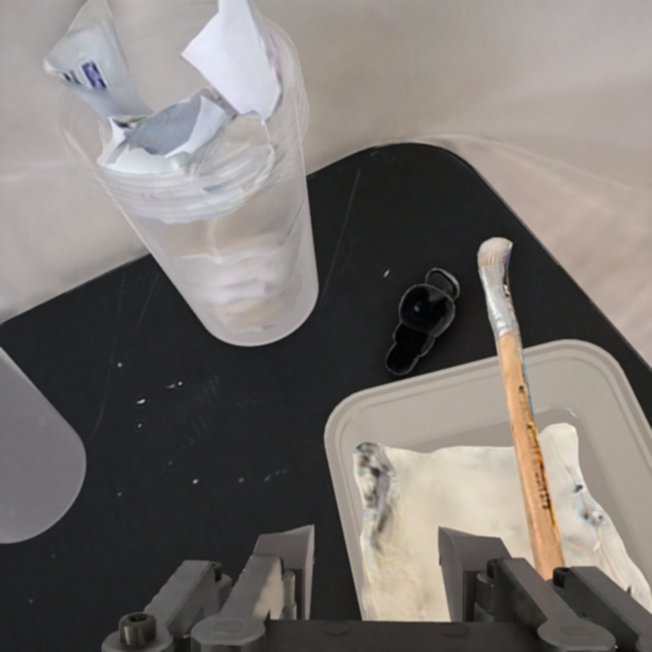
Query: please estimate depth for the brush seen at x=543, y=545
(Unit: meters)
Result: Approximately 0.263 m
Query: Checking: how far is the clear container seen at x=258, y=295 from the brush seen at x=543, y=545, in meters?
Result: Approximately 0.153 m
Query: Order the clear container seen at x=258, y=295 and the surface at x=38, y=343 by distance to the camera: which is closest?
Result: The clear container seen at x=258, y=295
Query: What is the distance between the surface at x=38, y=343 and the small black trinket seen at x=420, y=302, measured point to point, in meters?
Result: Approximately 0.198 m
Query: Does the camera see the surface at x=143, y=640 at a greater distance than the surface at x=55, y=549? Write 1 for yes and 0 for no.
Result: 0
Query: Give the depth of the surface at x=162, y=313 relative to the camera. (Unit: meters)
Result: Approximately 0.397 m
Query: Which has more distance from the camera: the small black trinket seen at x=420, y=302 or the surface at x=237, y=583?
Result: The small black trinket seen at x=420, y=302
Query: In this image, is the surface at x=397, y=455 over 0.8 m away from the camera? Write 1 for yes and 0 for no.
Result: 0
